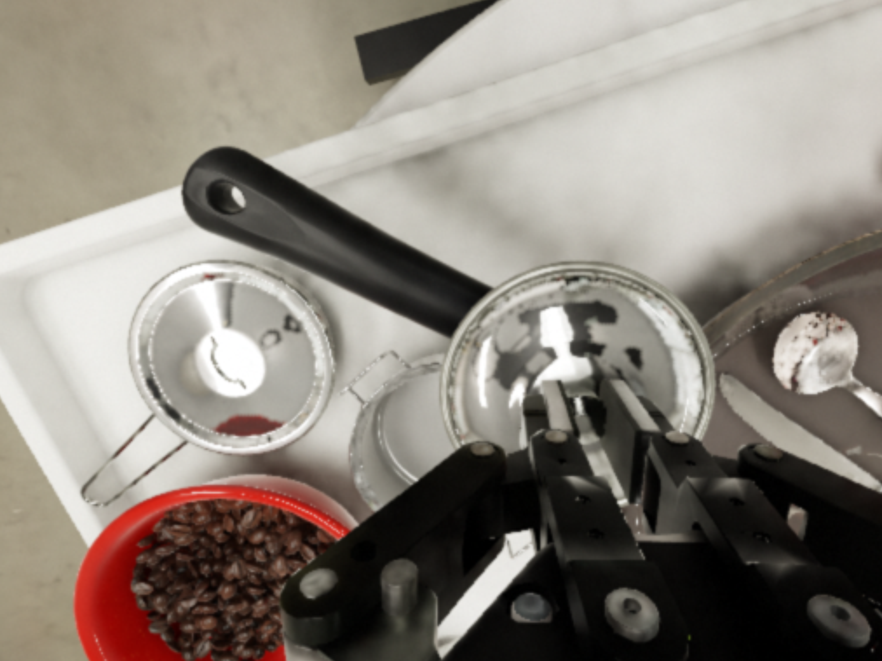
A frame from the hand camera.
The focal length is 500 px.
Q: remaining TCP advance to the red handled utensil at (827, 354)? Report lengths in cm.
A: 9.5 centimeters more.
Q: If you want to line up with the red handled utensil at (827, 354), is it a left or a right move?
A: Right for the red handled utensil at (827, 354).
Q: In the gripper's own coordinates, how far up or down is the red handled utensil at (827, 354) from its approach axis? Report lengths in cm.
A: Shift 1.4 centimeters down.
